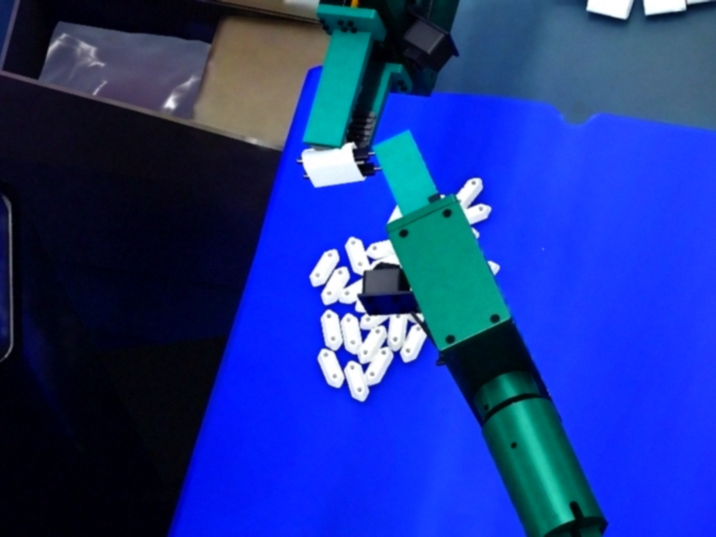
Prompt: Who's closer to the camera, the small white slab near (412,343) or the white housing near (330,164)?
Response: The white housing

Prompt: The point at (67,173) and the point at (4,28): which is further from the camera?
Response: The point at (4,28)

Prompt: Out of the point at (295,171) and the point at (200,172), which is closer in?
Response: The point at (295,171)

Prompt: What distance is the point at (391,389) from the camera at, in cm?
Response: 184 cm

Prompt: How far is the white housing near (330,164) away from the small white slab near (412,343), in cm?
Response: 35 cm

